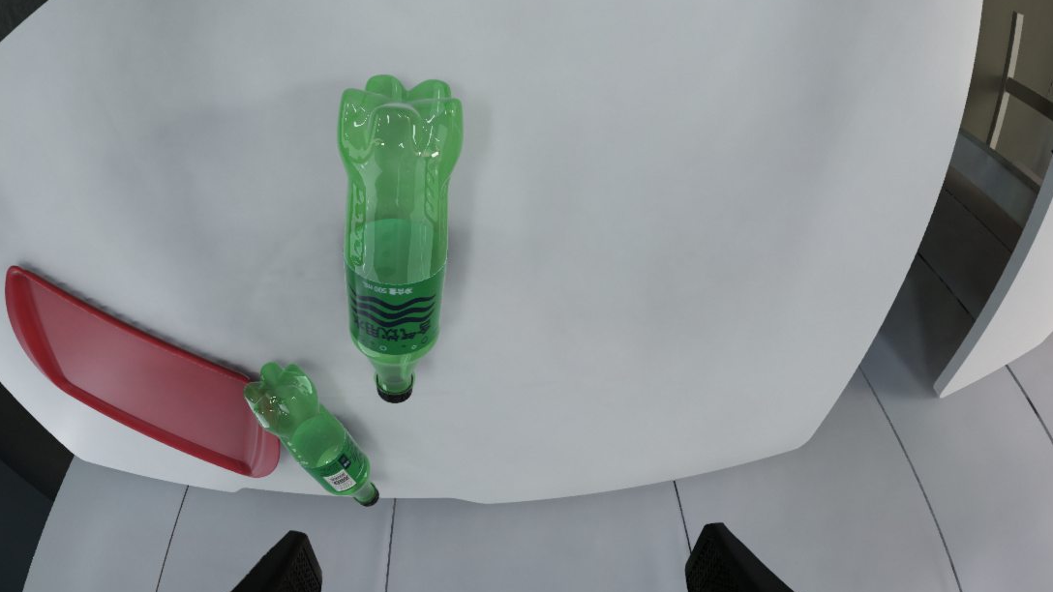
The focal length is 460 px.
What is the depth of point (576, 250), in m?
0.310
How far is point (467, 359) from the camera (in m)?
0.379
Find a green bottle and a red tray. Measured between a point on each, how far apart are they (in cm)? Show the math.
Green bottle: pixel (390, 281), depth: about 24.3 cm
Red tray: pixel (230, 436), depth: about 47.8 cm
Gap in the image plane: about 34.6 cm
Depth gap = 47.8 - 24.3 = 23.5 cm
Distance = sqrt(gap in the image plane^2 + depth gap^2) = sqrt(34.6^2 + 23.5^2) = 41.8 cm
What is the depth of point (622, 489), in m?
0.557
